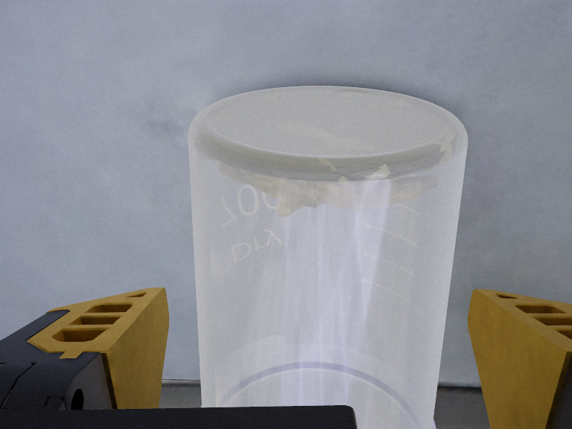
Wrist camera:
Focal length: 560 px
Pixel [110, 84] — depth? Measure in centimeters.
24.1 centimetres.
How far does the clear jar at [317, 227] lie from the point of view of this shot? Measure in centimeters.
Close to 14.1 centimetres.
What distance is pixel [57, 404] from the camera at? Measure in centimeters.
9.6 centimetres.
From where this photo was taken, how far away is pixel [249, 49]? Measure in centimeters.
21.4 centimetres or so.
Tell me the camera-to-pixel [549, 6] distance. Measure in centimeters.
About 17.5 centimetres from the camera.
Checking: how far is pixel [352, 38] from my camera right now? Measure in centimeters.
It's about 19.9 centimetres away.
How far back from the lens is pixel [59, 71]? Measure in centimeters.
Depth: 24.6 centimetres.
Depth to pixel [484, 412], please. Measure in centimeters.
Roughly 24.7 centimetres.
